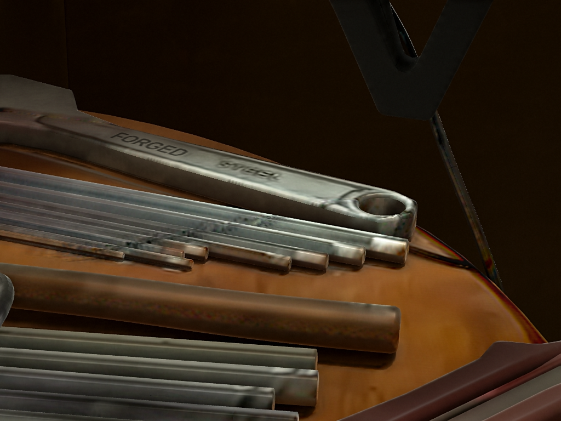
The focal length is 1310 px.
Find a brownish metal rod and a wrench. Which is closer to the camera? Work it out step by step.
Brownish metal rod: at (144, 307), depth ≈ 40.6 cm
Wrench: at (318, 197), depth ≈ 48.1 cm
Comparison: 40.6 < 48.1
Answer: brownish metal rod
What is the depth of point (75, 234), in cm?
46.8
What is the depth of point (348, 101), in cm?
101.3
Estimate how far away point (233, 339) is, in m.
0.41
